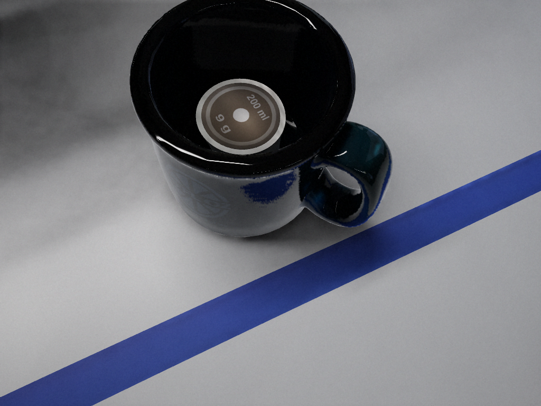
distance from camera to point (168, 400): 10.3 inches
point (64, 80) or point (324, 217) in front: point (324, 217)
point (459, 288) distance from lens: 11.6 inches
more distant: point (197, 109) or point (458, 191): point (458, 191)
